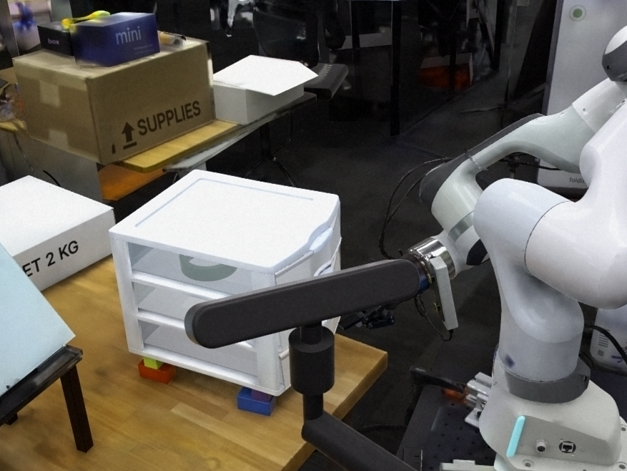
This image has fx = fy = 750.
dist point (x=417, y=391) to the small dark brown table located at (x=80, y=421) (centimeters)?
About 58 cm
Report the depth value at the small dark brown table located at (x=80, y=421). (in centimeters)
About 121 cm
Point (x=432, y=299) vs point (x=593, y=396): is the first one nearer the camera?
No
Estimate the camera's range to point (x=417, y=391). (in centimeters)
About 135 cm
Depth check: is point (x=190, y=197) in front of point (x=579, y=295) from the camera's point of view?
No
Depth estimate for point (x=31, y=314), please. (in centimeters)
About 114 cm
Depth to point (x=502, y=245), please. (in centimeters)
About 100 cm
Please give distance of point (x=593, y=396) from point (x=31, y=314). (in centimeters)
About 84 cm
